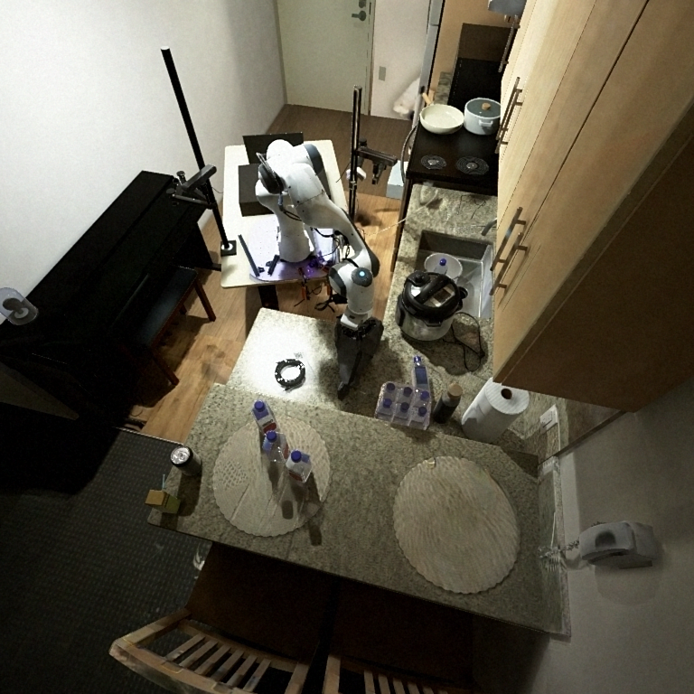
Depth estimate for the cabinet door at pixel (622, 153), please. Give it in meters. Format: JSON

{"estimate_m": 0.5}

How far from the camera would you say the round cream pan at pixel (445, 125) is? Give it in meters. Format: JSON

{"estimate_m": 2.5}

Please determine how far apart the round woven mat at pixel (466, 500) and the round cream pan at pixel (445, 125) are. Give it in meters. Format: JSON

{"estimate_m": 2.4}

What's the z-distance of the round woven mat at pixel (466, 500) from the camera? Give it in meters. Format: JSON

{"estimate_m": 1.2}

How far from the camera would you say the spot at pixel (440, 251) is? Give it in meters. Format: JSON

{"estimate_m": 2.2}

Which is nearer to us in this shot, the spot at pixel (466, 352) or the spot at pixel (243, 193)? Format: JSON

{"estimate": "spot at pixel (466, 352)"}

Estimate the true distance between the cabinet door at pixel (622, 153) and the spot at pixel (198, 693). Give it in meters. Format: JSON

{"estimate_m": 1.3}

